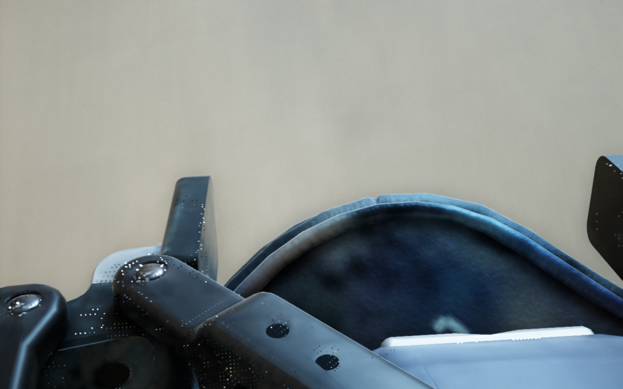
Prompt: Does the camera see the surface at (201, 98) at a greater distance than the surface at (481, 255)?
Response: Yes.

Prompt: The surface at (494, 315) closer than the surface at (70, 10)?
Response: Yes.

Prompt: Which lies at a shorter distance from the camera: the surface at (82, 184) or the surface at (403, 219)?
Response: The surface at (403, 219).

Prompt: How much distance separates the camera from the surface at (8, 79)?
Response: ~209 mm.

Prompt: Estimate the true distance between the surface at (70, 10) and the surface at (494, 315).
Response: ~156 mm.

